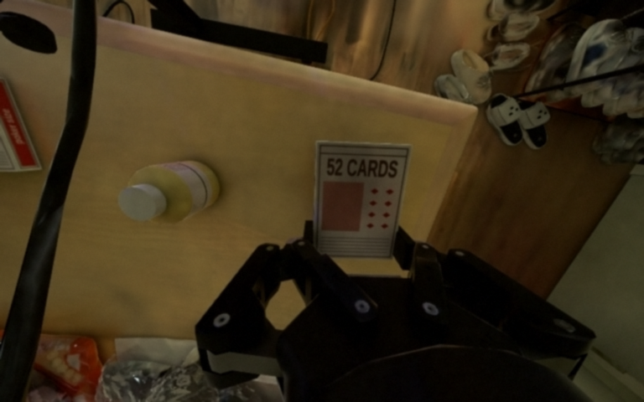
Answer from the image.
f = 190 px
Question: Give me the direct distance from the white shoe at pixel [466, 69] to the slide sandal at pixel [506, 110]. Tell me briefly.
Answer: About 26.0 cm.

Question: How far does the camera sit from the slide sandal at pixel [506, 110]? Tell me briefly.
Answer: 84.6 cm, roughly.

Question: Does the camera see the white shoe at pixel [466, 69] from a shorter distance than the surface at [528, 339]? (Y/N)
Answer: N

